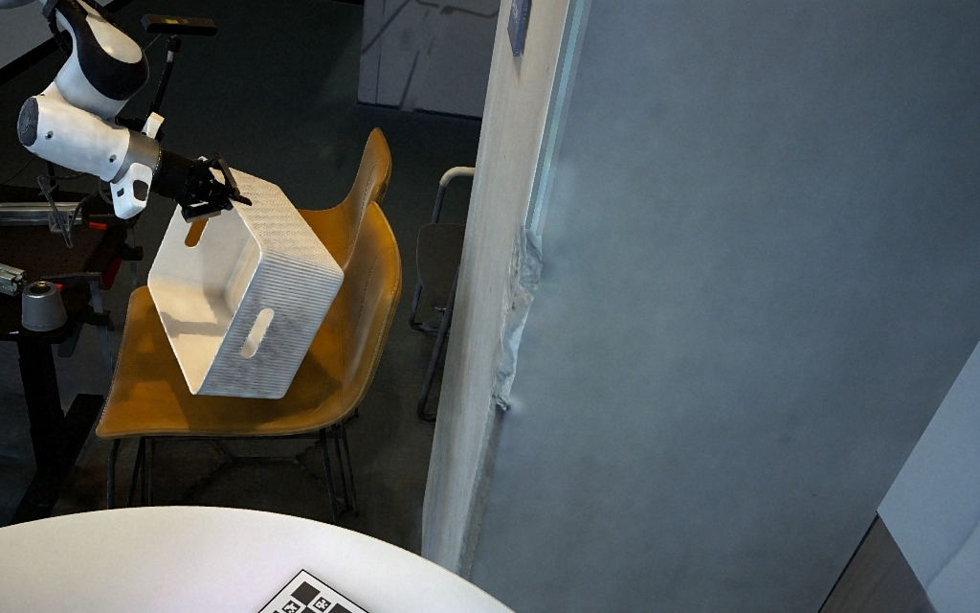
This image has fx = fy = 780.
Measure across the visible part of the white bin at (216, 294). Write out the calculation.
True span ≈ 39.6 cm
Opposite edges: (187, 384), (285, 195)
Span in pixels = √((285 - 187)² + (384 - 195)²) = 213 px
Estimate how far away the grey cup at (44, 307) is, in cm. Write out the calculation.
True span ≈ 9.6 cm
Opposite edges: (44, 280), (44, 331)
Span in pixels = 331 - 280 = 51 px
Depth = focal length × true span / span in pixels = 780 × 9.6 / 51 = 146.8 cm
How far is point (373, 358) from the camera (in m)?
1.37
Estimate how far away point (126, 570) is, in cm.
73.5
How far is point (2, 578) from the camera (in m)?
0.71
